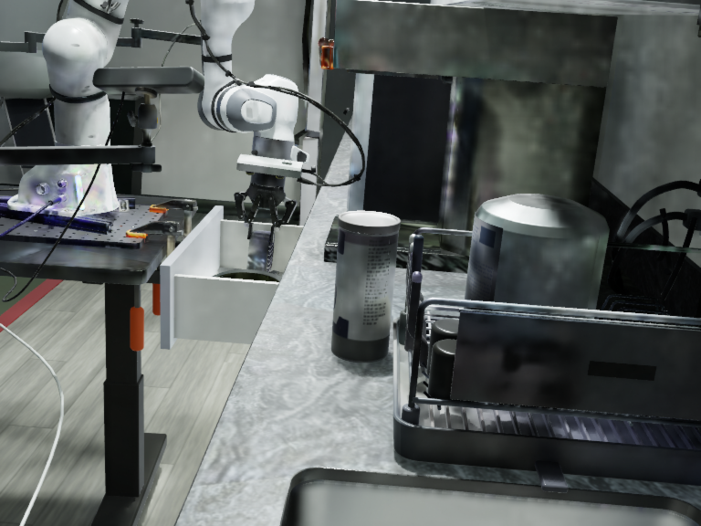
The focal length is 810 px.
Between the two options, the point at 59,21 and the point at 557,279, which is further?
the point at 59,21

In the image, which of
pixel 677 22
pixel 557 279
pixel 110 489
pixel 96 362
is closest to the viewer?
pixel 557 279

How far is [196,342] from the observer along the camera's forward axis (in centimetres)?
306.6

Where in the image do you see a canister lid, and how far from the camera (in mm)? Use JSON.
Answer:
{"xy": [351, 218], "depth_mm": 1006}

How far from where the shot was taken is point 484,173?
135.8 centimetres

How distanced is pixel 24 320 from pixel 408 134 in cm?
208.5

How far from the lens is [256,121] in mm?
1672

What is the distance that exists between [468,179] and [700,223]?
39.0 cm

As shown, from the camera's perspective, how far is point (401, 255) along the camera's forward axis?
4.621ft

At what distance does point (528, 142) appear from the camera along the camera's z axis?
1.338m

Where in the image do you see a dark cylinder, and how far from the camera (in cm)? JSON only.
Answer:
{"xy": [444, 361], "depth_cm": 78.9}

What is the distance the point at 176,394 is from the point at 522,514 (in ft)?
6.637

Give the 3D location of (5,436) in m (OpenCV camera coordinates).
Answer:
(-0.999, 0.500, 2.349)

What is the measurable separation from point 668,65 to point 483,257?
720 mm

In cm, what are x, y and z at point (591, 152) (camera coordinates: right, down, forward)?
(39.7, -18.2, 133.5)

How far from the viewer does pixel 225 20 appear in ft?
5.332

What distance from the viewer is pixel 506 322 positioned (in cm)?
76.5

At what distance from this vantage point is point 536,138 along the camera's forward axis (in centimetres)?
133.5

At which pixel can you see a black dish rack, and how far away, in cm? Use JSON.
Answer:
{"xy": [641, 380], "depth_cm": 77.5}

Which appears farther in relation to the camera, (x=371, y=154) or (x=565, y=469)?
(x=371, y=154)
